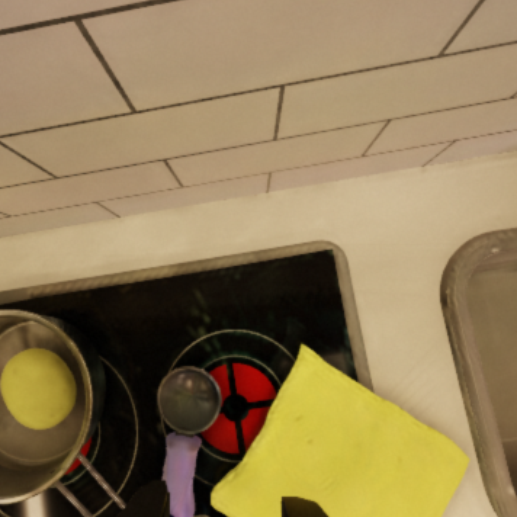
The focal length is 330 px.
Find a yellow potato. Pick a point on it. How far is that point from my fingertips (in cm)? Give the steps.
Where the fingertips would meet: pixel (225, 504), depth ~ 13.4 cm
Yellow potato: pixel (29, 379), depth ~ 17.2 cm
Forward = object depth - fingertip depth = 17.2 - 13.4 = 3.8 cm
Right of the fingertips ~ -10.2 cm
Down from the fingertips ~ -3.7 cm
Distance = sqrt(forward**2 + right**2 + down**2) = sqrt(3.8**2 + (-10.2)**2 + (-3.7)**2) = 11.5 cm
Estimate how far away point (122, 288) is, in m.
0.210
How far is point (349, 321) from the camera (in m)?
0.199
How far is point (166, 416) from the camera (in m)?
0.189
